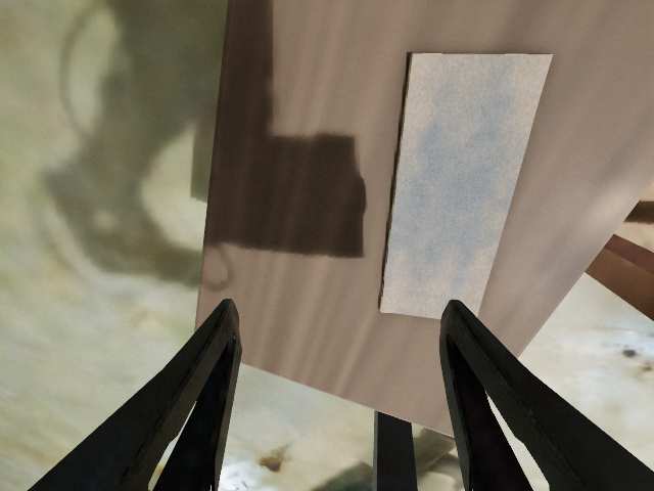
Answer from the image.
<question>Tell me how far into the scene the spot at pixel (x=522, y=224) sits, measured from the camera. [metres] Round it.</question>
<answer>0.17 meters</answer>
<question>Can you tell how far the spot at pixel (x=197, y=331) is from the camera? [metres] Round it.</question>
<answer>0.09 meters</answer>
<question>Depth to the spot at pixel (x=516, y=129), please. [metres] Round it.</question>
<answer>0.15 meters</answer>
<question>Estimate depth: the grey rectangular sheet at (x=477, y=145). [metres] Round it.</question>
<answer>0.16 meters</answer>
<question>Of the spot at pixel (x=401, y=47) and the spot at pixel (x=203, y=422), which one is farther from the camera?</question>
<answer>The spot at pixel (x=401, y=47)</answer>
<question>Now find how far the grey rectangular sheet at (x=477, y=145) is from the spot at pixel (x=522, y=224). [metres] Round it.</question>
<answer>0.05 meters</answer>
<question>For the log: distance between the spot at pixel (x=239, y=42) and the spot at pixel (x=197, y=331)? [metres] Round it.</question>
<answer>0.15 meters</answer>
